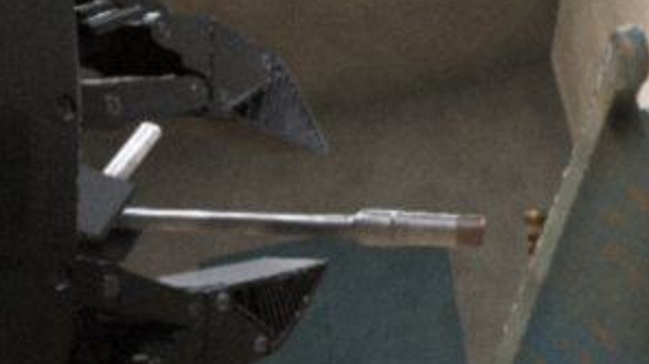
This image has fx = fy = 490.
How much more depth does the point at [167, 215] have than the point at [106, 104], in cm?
10.7 cm

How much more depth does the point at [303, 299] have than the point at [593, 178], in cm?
5.6 cm

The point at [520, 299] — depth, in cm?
11.7 cm

